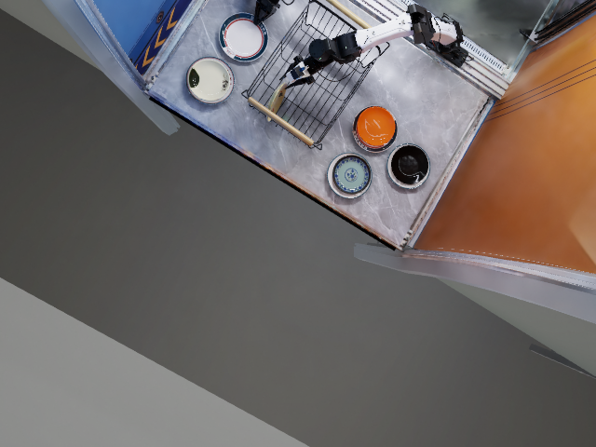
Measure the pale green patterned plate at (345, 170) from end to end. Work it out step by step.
Real span ≈ 15.4 cm
Endpoints: (351, 154), (351, 194)
Span in the image = 194 − 154 = 40 px
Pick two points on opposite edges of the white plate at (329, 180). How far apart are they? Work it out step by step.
Real span ≈ 18.1 cm
Endpoints: (349, 152), (349, 199)
Span in the image = 199 − 152 = 47 px
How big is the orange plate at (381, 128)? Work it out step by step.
Real span ≈ 15.1 cm
Endpoints: (375, 107), (375, 146)
Span in the image = 146 − 107 = 39 px
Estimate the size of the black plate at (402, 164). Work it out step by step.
Real span ≈ 15.2 cm
Endpoints: (409, 145), (409, 184)
Span in the image = 184 − 145 = 39 px
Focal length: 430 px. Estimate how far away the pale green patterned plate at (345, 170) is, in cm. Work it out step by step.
Depth = focal length × real span / span in the image = 430 × 15.4 / 40 = 165.6 cm
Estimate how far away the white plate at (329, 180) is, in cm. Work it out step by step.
Depth = focal length × real span / span in the image = 430 × 18.1 / 47 = 165.6 cm
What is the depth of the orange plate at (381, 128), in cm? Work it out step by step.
Depth = focal length × real span / span in the image = 430 × 15.1 / 39 = 166.5 cm
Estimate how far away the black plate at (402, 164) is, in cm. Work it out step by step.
Depth = focal length × real span / span in the image = 430 × 15.2 / 39 = 167.6 cm
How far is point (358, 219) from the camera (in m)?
1.671
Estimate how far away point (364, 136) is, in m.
1.655
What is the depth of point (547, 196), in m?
1.082
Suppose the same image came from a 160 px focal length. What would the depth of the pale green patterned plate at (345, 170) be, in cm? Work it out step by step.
Depth = focal length × real span / span in the image = 160 × 15.4 / 40 = 61.6 cm
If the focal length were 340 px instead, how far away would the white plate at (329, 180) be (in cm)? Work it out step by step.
Depth = focal length × real span / span in the image = 340 × 18.1 / 47 = 130.9 cm
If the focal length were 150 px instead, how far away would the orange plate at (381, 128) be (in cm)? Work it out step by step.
Depth = focal length × real span / span in the image = 150 × 15.1 / 39 = 58.1 cm
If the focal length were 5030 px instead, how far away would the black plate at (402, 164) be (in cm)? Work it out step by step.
Depth = focal length × real span / span in the image = 5030 × 15.2 / 39 = 1960.4 cm
